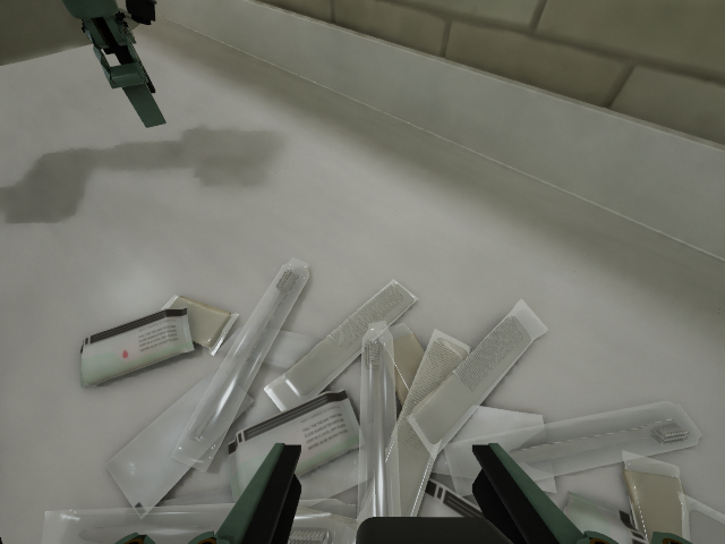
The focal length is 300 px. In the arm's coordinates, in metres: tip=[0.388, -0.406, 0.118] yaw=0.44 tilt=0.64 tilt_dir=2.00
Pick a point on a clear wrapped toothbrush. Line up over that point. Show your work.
Clear wrapped toothbrush: at (381, 448)
Spot straight below the gripper: (378, 459)
Gap right in the picture ≈ 0.002 m
Gap up in the picture ≈ 0.006 m
Picture right, in the arm's axes = (cos(yaw), sin(yaw)) = (cos(0.44), sin(0.44)) = (0.905, 0.426)
Picture up, in the arm's axes = (-sin(yaw), cos(yaw)) = (-0.426, 0.905)
Move = gap right × picture right + gap up × picture up = 0.002 × (0.905, 0.426) + 0.006 × (-0.426, 0.905) = (-0.001, 0.006) m
Goal = tip + move = (0.388, -0.406) + (-0.001, 0.006) = (0.387, -0.400) m
Distance to move = √((-0.001)² + 0.006²) = 0.006 m
Lined up to begin with (within 0.02 m)? 0.006 < 0.02, so yes
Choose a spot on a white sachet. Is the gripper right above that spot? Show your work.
White sachet: at (154, 476)
Spot straight below the gripper: (378, 459)
Gap right in the picture ≈ -0.155 m
Gap up in the picture ≈ -0.009 m
Picture right, in the arm's axes = (cos(yaw), sin(yaw)) = (cos(0.44), sin(0.44)) = (0.905, 0.426)
Picture up, in the arm's axes = (-sin(yaw), cos(yaw)) = (-0.426, 0.905)
Move = gap right × picture right + gap up × picture up = -0.155 × (0.905, 0.426) + (-0.009) × (-0.426, 0.905) = (-0.136, -0.074) m
Goal = tip + move = (0.388, -0.406) + (-0.136, -0.074) = (0.252, -0.480) m
Distance to move = √((-0.136)² + (-0.074)²) = 0.155 m
Lined up (within 0.02 m)? 0.155 ≥ 0.02, so no
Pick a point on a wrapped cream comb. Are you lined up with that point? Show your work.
Wrapped cream comb: at (300, 388)
Spot straight below the gripper: (378, 459)
Gap right in the picture ≈ -0.060 m
Gap up in the picture ≈ 0.050 m
Picture right, in the arm's axes = (cos(yaw), sin(yaw)) = (cos(0.44), sin(0.44)) = (0.905, 0.426)
Picture up, in the arm's axes = (-sin(yaw), cos(yaw)) = (-0.426, 0.905)
Move = gap right × picture right + gap up × picture up = -0.060 × (0.905, 0.426) + 0.050 × (-0.426, 0.905) = (-0.076, 0.020) m
Goal = tip + move = (0.388, -0.406) + (-0.076, 0.020) = (0.312, -0.386) m
Distance to move = √((-0.076)² + 0.020²) = 0.079 m
Lined up (within 0.02 m)? 0.079 ≥ 0.02, so no
